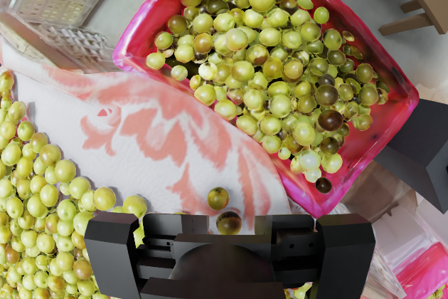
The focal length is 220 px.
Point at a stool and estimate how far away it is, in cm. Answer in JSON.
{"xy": [412, 20], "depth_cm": 30.1}
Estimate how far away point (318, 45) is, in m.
0.262
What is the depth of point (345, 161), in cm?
30.9
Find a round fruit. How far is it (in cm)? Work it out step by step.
Location: (227, 220)
Edges: (216, 222), (242, 222)
Apparent size = 242 - 216 = 26 px
Physical size: about 3.1 cm
Distance from the camera = focal length * physical size / apparent size = 220 * 3.1 / 26 = 26.2 cm
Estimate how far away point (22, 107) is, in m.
0.184
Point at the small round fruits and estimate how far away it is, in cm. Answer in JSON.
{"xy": [302, 107], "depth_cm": 29.5}
